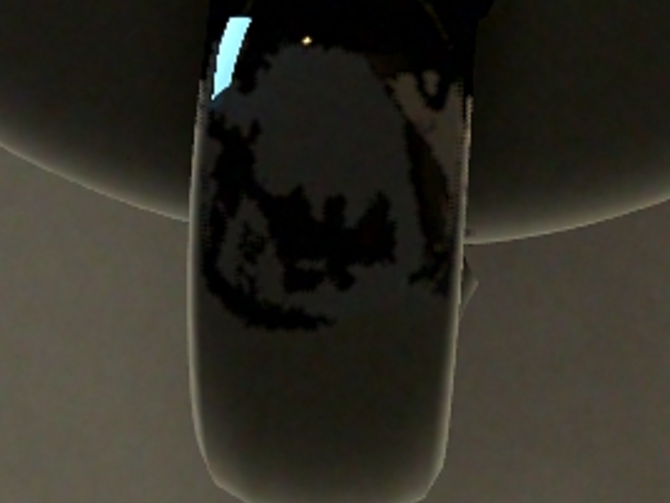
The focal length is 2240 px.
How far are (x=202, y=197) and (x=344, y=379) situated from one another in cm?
1.2

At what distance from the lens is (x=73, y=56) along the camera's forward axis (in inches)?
5.82

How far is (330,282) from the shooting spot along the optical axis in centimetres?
11.7

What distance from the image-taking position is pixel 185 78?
0.15m

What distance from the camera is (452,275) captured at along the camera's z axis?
12.0cm

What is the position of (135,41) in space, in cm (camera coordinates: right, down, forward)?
(-1.3, -1.4, 14.5)

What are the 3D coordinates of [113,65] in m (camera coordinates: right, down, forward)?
(-0.015, -0.012, 0.147)

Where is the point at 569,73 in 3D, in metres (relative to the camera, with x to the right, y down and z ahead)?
(0.015, -0.012, 0.145)

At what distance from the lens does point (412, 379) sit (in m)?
0.12

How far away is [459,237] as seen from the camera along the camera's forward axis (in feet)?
0.39

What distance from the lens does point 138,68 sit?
0.480 ft

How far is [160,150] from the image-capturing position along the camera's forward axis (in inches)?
5.97

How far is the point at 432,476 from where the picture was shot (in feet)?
0.44
